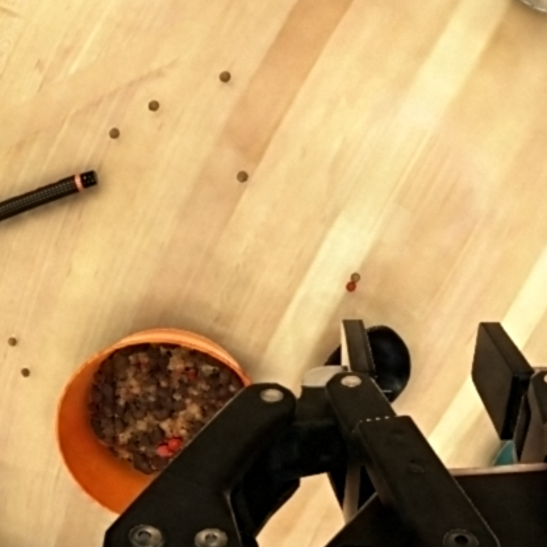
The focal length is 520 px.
Tell me the distance between point <108, 32> and point <259, 320>.
A) 344 mm B) 185 mm

B) 185 mm

quick check: point <108, 32> or point <514, 387> closer to cam?
A) point <108, 32> B) point <514, 387>

B) point <514, 387>

What's the camera's distance to point <259, 320>?
A) 497 mm B) 301 mm

B) 301 mm

how far away is point <94, 321> from the camera in this shot
A) 192 mm B) 292 mm C) 445 mm D) 679 mm

B) 292 mm

what depth is point <508, 321> at
A) 1139 mm B) 484 mm C) 743 mm D) 316 mm

D) 316 mm

